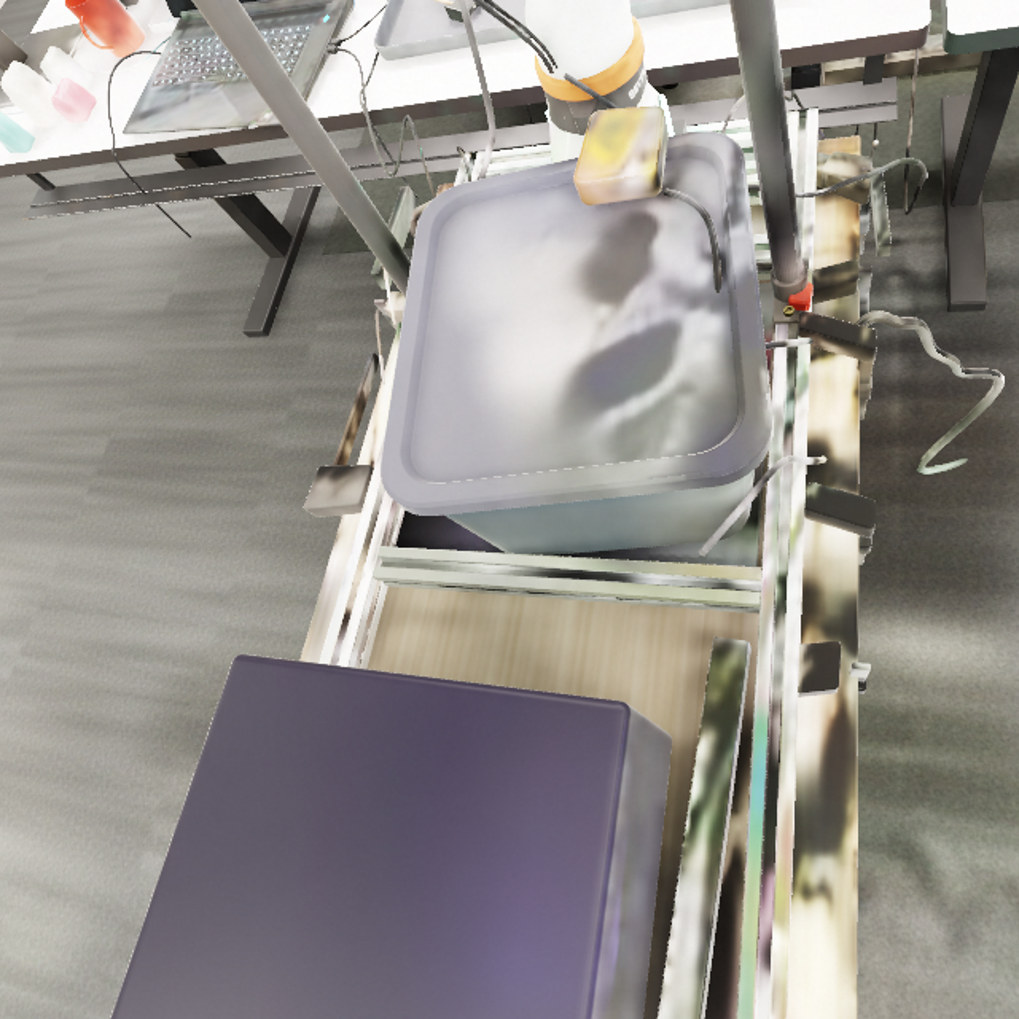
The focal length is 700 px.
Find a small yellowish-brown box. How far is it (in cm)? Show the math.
Location: (620, 144)
Edges: (616, 108), (625, 200)
Size in the image = √((625 − 616)² + (200 − 108)²) = 92 px
Actual size ≈ 9.0 cm
Distance = focal length × actual size / size in the image = 700 × 9.0 / 92 = 68.5 cm
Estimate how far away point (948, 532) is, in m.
1.328
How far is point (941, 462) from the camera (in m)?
1.380
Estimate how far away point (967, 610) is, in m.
1.269
